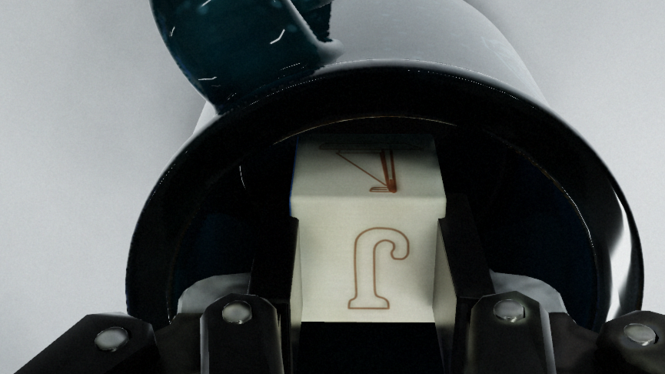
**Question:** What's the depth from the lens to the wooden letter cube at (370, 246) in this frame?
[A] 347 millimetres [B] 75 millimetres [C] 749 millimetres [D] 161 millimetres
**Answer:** D

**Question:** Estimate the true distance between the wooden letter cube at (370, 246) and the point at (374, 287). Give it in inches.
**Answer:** 0.4 inches

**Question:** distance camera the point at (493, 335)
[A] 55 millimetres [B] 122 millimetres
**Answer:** B

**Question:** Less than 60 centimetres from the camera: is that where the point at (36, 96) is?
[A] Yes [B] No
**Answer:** A

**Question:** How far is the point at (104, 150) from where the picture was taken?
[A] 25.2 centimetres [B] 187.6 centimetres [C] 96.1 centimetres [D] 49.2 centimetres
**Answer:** A

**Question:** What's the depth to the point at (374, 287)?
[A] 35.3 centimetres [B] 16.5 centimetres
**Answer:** B

